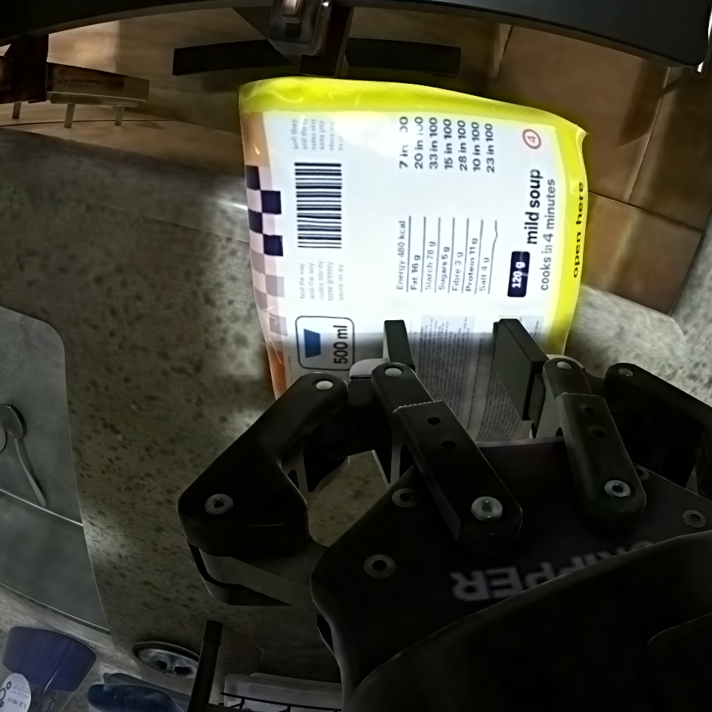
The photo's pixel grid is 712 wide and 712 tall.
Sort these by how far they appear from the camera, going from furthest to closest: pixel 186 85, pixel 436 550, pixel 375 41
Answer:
pixel 186 85 → pixel 375 41 → pixel 436 550

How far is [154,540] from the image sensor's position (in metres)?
0.286

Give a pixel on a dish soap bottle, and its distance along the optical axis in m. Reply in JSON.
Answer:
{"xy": [50, 655], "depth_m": 0.350}

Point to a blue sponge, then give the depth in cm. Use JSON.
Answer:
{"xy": [128, 703], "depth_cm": 27.5}

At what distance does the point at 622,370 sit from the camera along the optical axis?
0.118 m

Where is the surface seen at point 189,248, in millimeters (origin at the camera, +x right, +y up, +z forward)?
(-75, 47, 193)

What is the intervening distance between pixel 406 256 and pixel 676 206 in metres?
0.251

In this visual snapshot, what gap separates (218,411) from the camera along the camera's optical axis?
0.233 metres

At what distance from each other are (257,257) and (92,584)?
0.498 metres

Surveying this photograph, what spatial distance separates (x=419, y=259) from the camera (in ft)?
0.530

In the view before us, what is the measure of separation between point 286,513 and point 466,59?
1063 mm

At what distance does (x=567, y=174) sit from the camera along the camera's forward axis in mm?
149

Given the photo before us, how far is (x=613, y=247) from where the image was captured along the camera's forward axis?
13.54 inches

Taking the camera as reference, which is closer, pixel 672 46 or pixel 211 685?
pixel 672 46

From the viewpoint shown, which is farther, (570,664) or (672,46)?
(672,46)

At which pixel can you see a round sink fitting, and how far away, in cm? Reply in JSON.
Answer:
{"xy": [158, 658], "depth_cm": 37.6}

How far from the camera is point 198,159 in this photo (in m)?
0.398

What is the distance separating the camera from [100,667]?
423 mm

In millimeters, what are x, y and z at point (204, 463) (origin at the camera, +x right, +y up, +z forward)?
(-86, -63, 250)

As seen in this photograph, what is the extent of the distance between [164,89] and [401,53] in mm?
553
